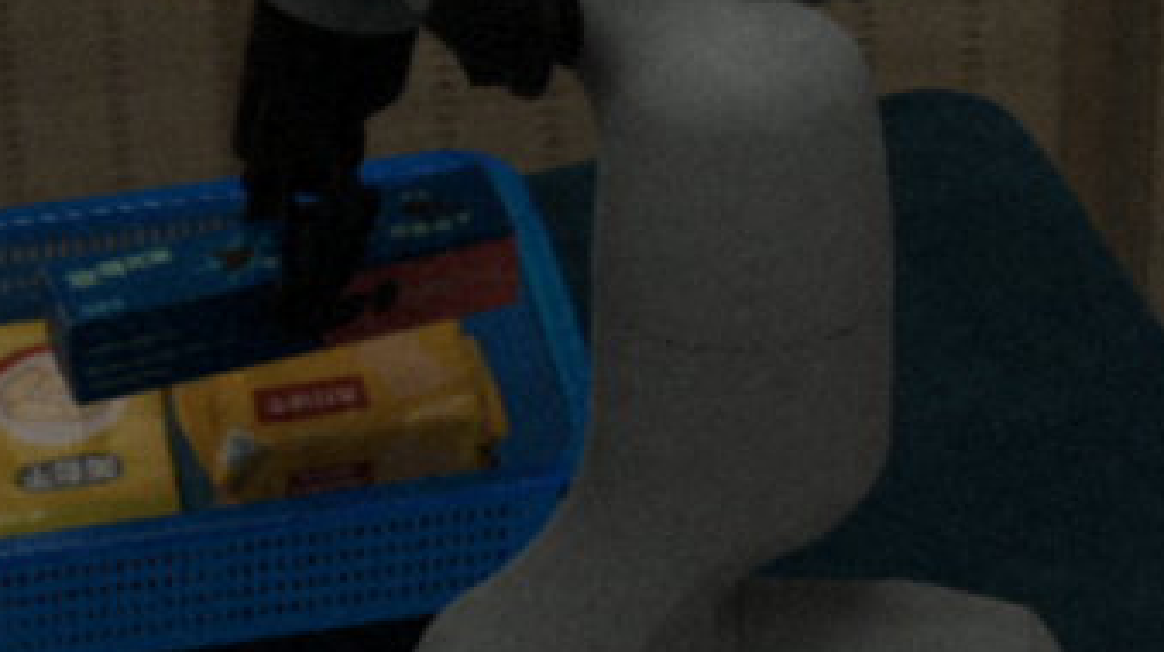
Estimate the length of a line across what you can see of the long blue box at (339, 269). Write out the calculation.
Real size ≈ 22.0 cm
Edges: (48, 339), (514, 228)
Size in pixels = √((514 − 48)² + (339 − 228)²) = 479 px
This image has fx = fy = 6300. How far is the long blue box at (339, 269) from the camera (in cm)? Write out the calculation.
Depth = focal length × real size / size in pixels = 6300 × 22.0 / 479 = 289.4 cm
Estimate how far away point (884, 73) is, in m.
3.856
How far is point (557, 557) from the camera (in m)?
2.339
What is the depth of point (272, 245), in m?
2.890
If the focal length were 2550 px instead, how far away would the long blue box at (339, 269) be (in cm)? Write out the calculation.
Depth = focal length × real size / size in pixels = 2550 × 22.0 / 479 = 117.1 cm
